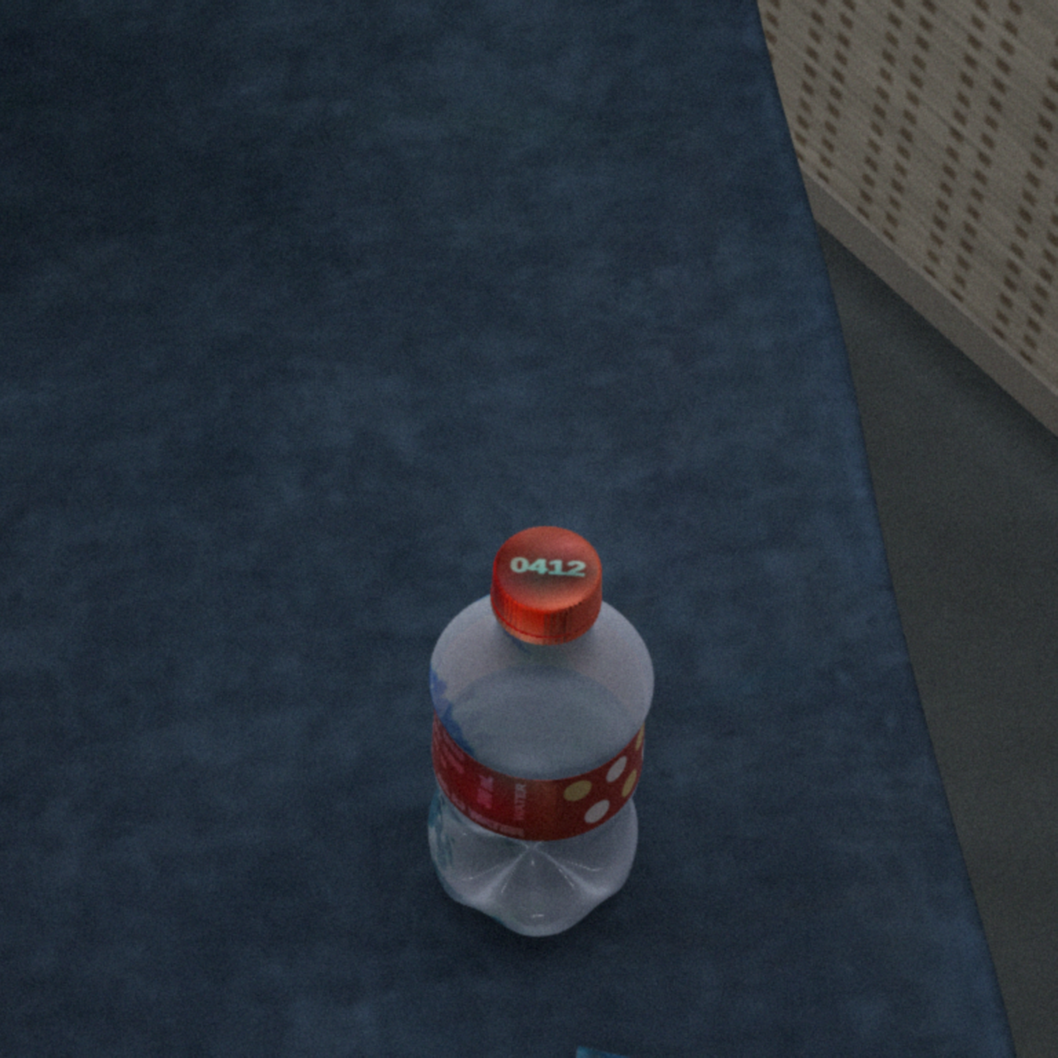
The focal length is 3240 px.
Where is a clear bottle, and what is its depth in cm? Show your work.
Position in the image: (539, 869)
Endpoints: (432, 760), (640, 773)
Span in pixels = √((640 − 432)² + (773 − 760)²) = 208 px
Real span ≈ 6.0 cm
Depth = focal length × real span / span in pixels = 3240 × 6.0 / 208 = 93.5 cm
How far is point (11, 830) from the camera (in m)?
1.005
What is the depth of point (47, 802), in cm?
101.1
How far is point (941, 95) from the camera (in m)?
1.892
